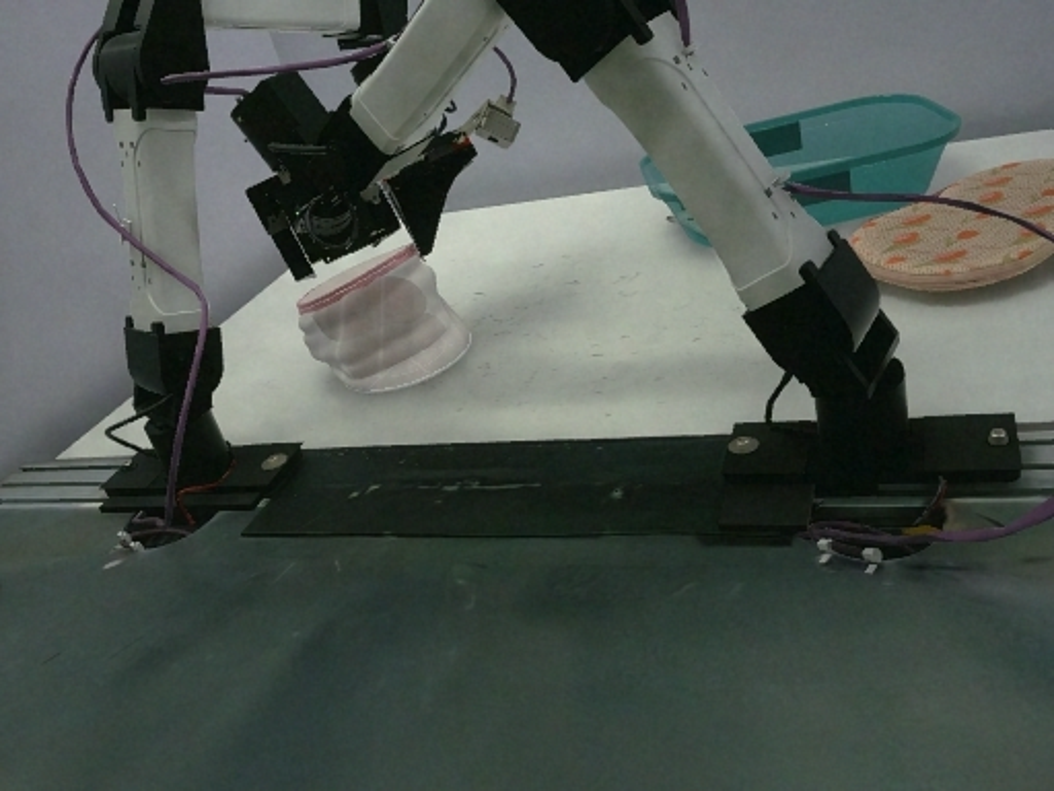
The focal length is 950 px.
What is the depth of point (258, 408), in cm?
106.0
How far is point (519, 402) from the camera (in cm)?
92.5
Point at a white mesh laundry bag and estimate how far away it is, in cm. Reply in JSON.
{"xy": [388, 293], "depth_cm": 100.7}
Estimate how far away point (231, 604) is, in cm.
74.6
